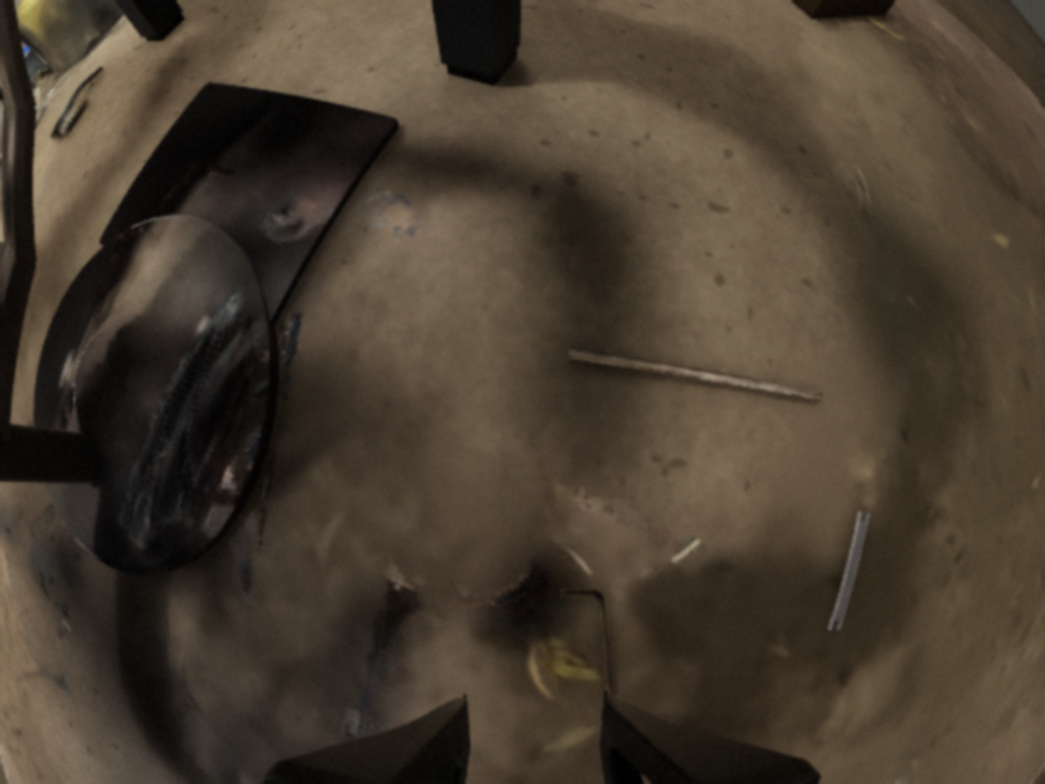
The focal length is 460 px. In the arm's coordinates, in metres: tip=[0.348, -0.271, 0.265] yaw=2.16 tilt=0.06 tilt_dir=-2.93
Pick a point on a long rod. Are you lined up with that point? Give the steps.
Long rod: at (671, 368)
Spot straight below the gripper: (522, 576)
Error right in the picture ≈ 0.098 m
Error up in the picture ≈ 0.133 m
Picture right, in the arm's axes = (cos(yaw), sin(yaw)) = (cos(2.16), sin(2.16)) = (-0.556, 0.831)
Picture up, in the arm's axes = (-sin(yaw), cos(yaw)) = (-0.831, -0.556)
Move = error right × picture right + error up × picture up = 0.098 × (-0.556, 0.831) + 0.133 × (-0.831, -0.556) = (-0.165, 0.007) m
Target = tip + move = (0.348, -0.271) + (-0.165, 0.007) = (0.183, -0.264) m
Length of the move = √((-0.165)² + 0.007²) = 0.165 m
Lined up (within 0.02 m)? 0.165 ≥ 0.02, so no
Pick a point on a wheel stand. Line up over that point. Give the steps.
Wheel stand: at (155, 293)
Spot straight below the gripper: (522, 576)
Error right in the picture ≈ -0.283 m
Error up in the picture ≈ 0.192 m
Picture right, in the arm's axes = (cos(yaw), sin(yaw)) = (cos(2.16), sin(2.16)) = (-0.556, 0.831)
Picture up, in the arm's axes = (-sin(yaw), cos(yaw)) = (-0.831, -0.556)
Move = error right × picture right + error up × picture up = -0.283 × (-0.556, 0.831) + 0.192 × (-0.831, -0.556) = (-0.002, -0.342) m
Target = tip + move = (0.348, -0.271) + (-0.002, -0.342) = (0.346, -0.613) m
Length of the move = √((-0.002)² + (-0.342)²) = 0.342 m
Already lined up (within 0.02 m)? 0.342 ≥ 0.02, so no
